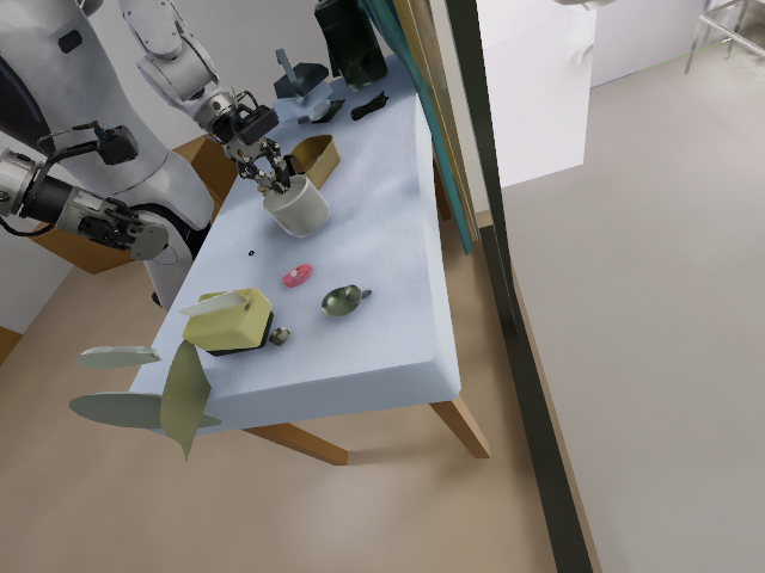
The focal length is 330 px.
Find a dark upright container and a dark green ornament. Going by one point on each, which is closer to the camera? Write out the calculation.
Dark upright container: pixel (347, 36), depth ≈ 96.7 cm
Dark green ornament: pixel (354, 295), depth ≈ 49.1 cm
Compare the depths: 49.1 < 96.7
Closer to the camera: dark green ornament
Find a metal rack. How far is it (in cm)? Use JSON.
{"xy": [751, 47], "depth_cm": 126.7}
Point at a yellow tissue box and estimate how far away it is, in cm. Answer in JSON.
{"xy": [221, 325], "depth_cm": 49.5}
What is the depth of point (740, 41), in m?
1.305
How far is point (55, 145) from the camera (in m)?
0.700
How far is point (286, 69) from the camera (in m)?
1.062
